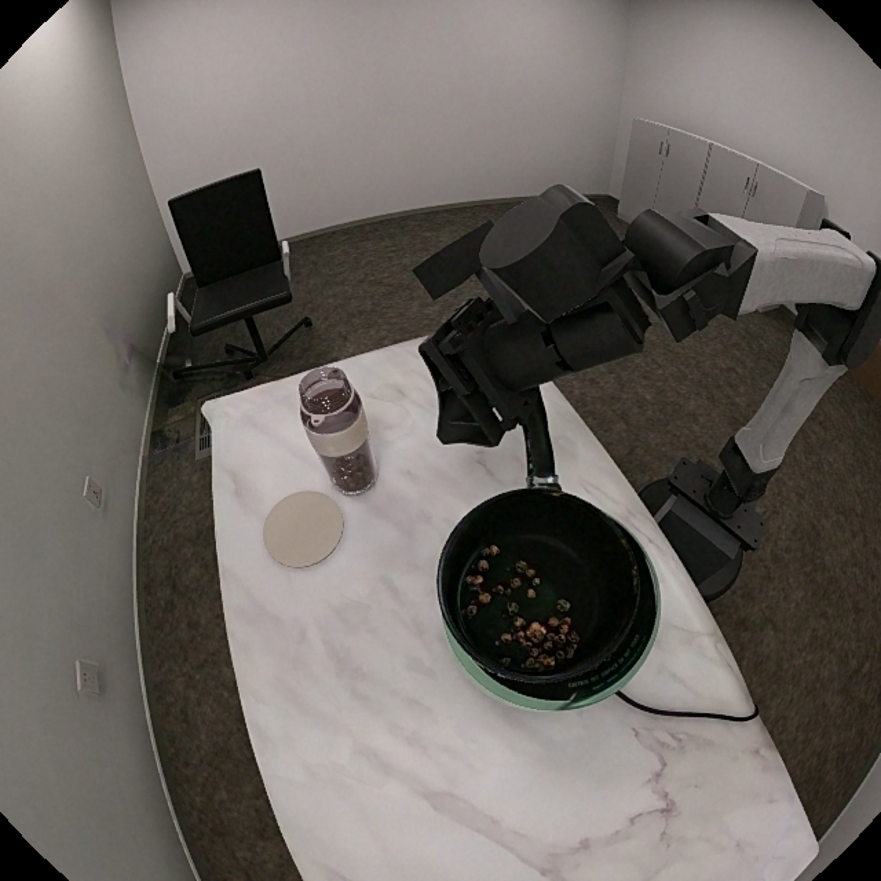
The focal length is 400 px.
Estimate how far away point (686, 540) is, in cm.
55.1
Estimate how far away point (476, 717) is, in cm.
38.4
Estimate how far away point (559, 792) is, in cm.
31.6
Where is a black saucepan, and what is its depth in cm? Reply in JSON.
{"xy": [544, 519], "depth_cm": 42.9}
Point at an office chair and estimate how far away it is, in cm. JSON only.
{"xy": [219, 264], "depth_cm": 152.9}
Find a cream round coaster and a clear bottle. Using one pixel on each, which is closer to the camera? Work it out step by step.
Cream round coaster: pixel (288, 525), depth: about 54.7 cm
Clear bottle: pixel (339, 419), depth: about 45.8 cm
Depths: 45.8 < 54.7
Closer: clear bottle
